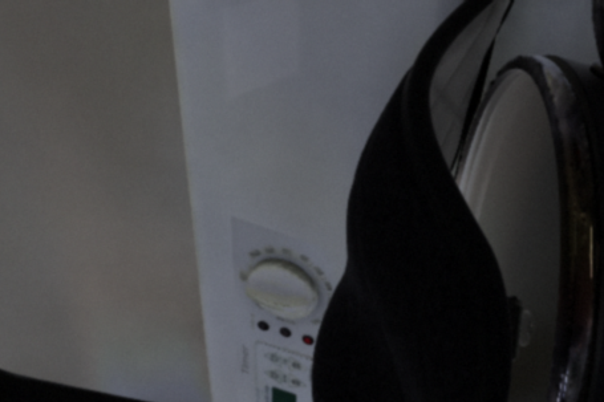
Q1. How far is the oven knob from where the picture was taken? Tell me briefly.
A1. That's 416 mm.

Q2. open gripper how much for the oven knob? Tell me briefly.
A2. I'd put it at 50 mm.

